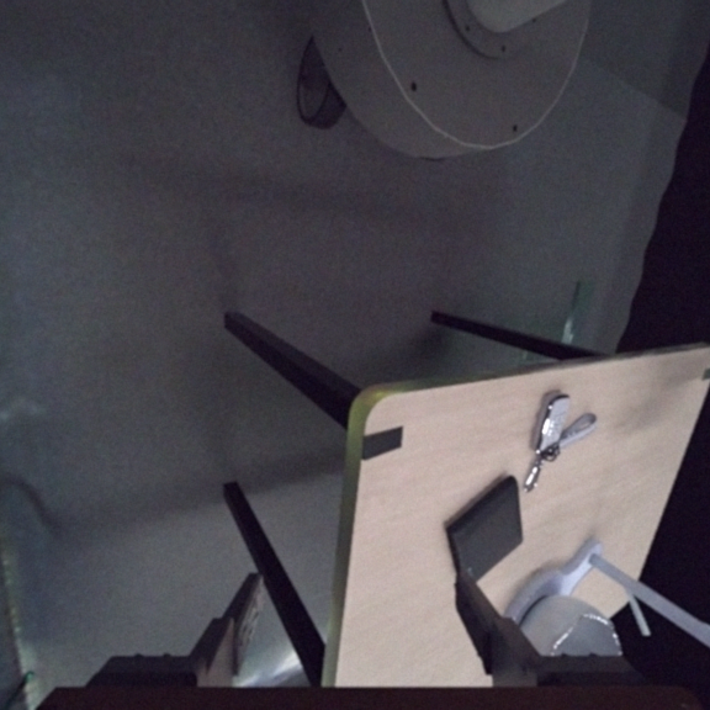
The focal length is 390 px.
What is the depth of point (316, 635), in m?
0.641
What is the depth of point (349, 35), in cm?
57.6
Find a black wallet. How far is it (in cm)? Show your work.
Position in the image: (482, 535)
Opposite edges: (452, 562), (520, 504)
Size in the image = √((520 - 452)² + (562 - 504)²) = 89 px
True size ≈ 10.1 cm
Depth = focal length · true size / size in the image = 390 · 10.1 / 89 = 44.3 cm
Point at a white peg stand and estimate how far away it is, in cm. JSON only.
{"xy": [545, 586], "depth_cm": 56.5}
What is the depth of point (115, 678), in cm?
10.2
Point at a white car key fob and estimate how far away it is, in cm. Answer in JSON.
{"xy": [557, 411], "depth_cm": 43.8}
